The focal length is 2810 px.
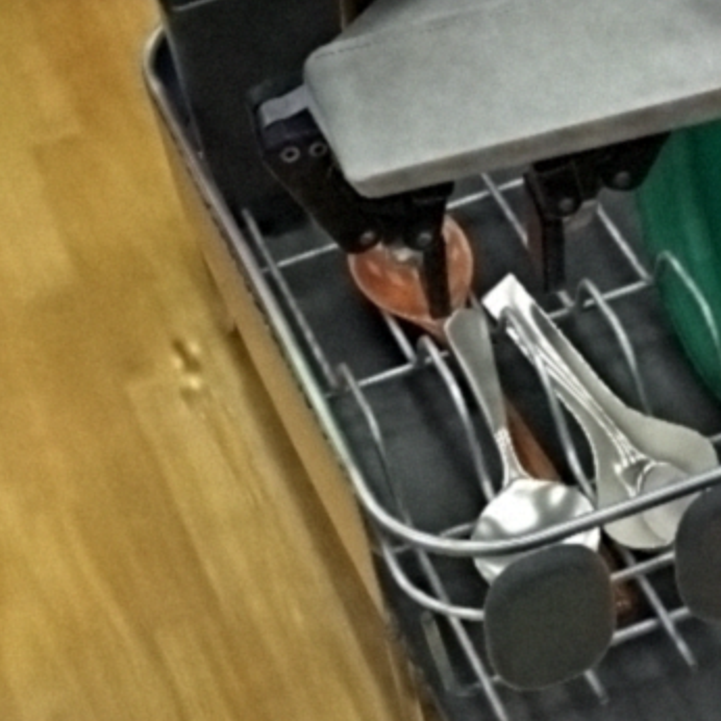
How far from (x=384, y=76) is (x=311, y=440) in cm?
23.5

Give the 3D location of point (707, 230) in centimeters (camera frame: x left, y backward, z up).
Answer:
(-12.6, -102.8, 4.7)

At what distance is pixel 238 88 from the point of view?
3.502ft

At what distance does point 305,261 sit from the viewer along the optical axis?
42.52 inches

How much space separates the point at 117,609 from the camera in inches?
40.19

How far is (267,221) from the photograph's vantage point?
1.126 metres

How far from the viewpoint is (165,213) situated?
3.949ft

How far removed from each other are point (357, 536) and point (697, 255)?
0.202 m

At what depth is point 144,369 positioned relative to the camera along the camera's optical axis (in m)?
1.125

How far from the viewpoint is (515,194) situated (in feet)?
3.646

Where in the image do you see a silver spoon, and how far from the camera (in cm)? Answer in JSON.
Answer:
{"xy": [467, 336], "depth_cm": 100.5}

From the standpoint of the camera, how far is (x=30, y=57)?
4.327 ft

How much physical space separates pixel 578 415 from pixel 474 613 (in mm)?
127

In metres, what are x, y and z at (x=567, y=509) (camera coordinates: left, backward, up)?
(-0.069, -0.930, -0.049)
